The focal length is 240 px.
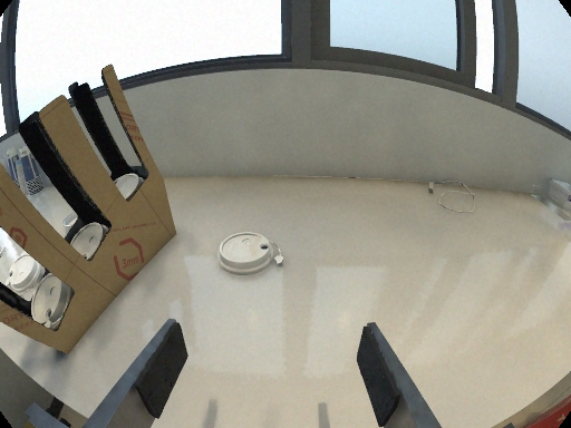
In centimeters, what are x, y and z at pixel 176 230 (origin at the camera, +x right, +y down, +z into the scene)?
(-21.1, 3.1, 43.0)

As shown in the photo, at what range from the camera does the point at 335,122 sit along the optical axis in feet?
1.961

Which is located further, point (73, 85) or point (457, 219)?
point (457, 219)

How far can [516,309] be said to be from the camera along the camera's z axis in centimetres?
22.1

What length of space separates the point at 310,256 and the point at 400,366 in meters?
0.296

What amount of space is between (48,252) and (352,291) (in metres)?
0.377

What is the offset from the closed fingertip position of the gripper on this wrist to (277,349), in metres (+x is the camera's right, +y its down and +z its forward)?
(-0.001, 0.080, 0.124)

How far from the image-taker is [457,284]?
28.9cm

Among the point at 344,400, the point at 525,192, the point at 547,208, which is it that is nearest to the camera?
the point at 344,400

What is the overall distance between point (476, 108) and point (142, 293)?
95.0cm

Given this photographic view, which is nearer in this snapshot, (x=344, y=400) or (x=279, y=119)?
(x=344, y=400)

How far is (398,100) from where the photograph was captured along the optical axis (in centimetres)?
55.4

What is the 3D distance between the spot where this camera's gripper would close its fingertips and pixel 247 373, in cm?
14.0

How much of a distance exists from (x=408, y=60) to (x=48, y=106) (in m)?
0.775

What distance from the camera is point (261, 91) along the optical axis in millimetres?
566

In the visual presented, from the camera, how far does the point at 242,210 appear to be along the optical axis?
50.0 centimetres

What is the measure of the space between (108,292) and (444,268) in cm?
51.1

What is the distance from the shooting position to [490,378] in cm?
15.1

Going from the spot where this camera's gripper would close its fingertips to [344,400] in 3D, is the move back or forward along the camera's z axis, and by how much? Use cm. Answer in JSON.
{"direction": "forward", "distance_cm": 6.9}

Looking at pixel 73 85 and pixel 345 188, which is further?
pixel 345 188

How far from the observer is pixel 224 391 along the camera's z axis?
0.590 ft

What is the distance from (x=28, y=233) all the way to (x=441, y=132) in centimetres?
89.1

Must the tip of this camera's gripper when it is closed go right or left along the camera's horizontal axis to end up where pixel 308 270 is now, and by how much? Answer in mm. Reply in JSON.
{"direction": "right", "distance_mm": 41}

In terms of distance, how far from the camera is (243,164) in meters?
0.667

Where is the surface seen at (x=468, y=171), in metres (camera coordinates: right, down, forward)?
(0.619, -0.145, 0.632)

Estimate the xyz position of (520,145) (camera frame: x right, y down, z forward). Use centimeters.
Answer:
(87.8, -25.7, 55.8)

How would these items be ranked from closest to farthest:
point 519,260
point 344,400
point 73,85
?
point 344,400 < point 73,85 < point 519,260
